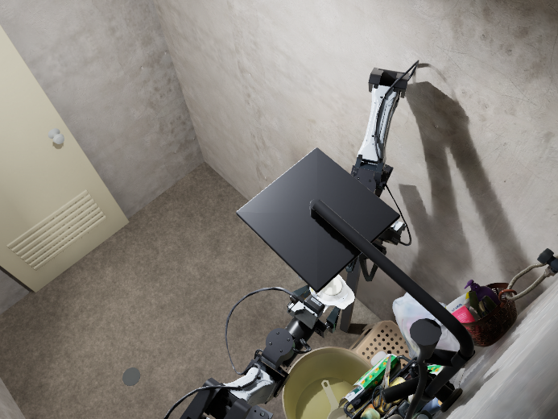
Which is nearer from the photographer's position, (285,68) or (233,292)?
(285,68)

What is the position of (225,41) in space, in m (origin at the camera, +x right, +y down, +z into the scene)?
(-0.213, -0.662, 2.053)

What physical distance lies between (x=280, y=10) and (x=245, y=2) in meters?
0.183

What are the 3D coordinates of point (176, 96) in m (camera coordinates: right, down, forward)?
(-0.555, -0.614, 2.828)

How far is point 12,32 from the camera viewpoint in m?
1.974

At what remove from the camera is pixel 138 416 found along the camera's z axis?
265.2cm

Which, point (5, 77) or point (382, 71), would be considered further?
point (5, 77)

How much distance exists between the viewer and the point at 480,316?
155.8 centimetres

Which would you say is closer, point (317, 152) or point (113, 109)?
point (317, 152)

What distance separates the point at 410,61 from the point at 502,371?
0.845 meters

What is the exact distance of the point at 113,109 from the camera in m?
2.570

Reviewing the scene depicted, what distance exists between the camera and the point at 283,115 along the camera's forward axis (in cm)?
209.7

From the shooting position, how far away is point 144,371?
2763mm

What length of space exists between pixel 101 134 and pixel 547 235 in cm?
208.2

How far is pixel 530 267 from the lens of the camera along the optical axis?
4.351ft

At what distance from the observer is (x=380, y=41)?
137.3cm

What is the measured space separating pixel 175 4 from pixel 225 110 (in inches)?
21.61
